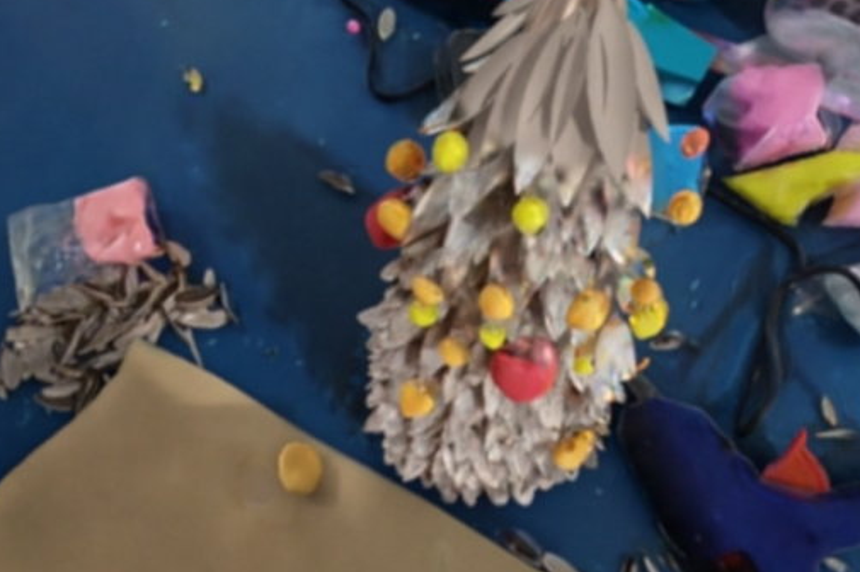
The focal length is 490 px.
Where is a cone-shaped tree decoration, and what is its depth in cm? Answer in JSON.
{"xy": [571, 177], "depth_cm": 8.0}
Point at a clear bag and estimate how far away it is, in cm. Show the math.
Position in the image: (101, 223)
Edge pixels: (13, 263), (156, 220)
Apparent size = √((156 - 13)² + (263 - 220)²) = 149 px
True size ≈ 8.1 cm
Depth = focal length × true size / apparent size = 490 × 8.1 / 149 = 26.6 cm
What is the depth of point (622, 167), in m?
0.08
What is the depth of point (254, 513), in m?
0.23
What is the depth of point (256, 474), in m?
0.23
